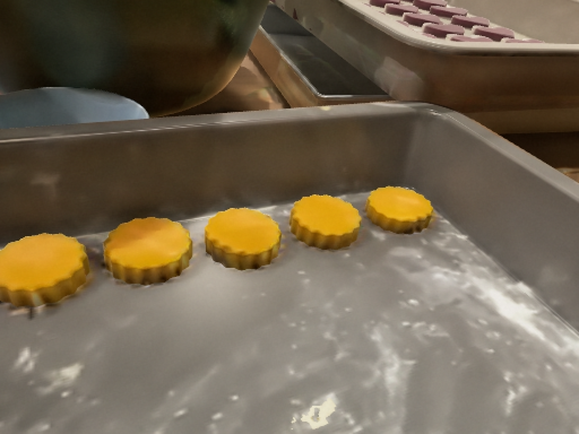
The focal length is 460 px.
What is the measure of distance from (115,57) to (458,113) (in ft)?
0.652

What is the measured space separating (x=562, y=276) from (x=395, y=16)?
41.5 cm

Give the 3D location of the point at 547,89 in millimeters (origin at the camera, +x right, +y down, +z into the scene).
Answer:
(181, -89, 322)

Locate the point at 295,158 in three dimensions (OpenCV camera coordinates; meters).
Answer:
(0.003, -0.031, 0.248)

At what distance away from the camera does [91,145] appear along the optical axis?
0.203m

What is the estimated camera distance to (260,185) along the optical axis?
0.245 meters

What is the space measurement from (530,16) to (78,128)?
19.99 inches

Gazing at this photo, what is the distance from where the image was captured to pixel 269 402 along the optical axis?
0.514ft

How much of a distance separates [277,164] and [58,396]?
0.478 ft

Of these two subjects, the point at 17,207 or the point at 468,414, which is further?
the point at 17,207

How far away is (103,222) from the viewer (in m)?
0.217

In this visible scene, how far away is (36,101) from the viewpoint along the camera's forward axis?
259 millimetres

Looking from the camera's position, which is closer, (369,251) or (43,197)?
(43,197)

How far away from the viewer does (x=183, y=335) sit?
0.175 m

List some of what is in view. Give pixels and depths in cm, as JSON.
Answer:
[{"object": "orange flower cookie", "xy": [251, 234], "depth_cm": 21.5}]

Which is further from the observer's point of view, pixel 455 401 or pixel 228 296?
pixel 228 296

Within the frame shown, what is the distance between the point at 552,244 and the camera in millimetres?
211

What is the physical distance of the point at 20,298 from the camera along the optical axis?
176mm
